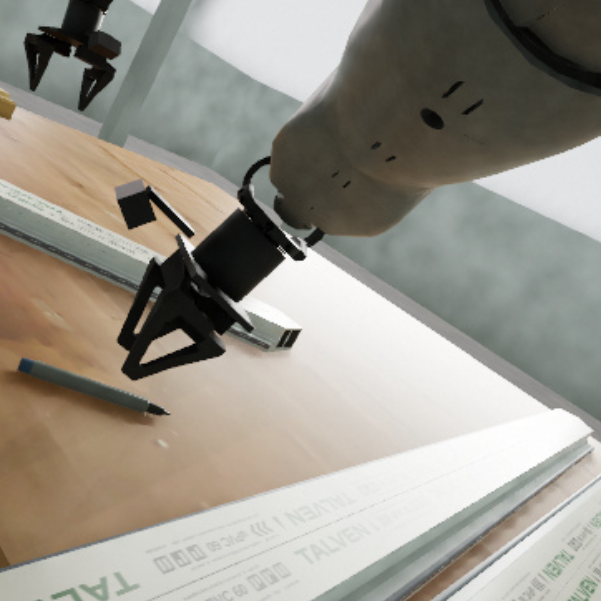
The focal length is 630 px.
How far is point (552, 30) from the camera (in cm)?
17.6
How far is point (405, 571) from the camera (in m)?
0.496
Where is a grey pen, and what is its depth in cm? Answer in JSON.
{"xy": [63, 376], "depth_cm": 50.7}
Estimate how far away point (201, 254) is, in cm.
49.0
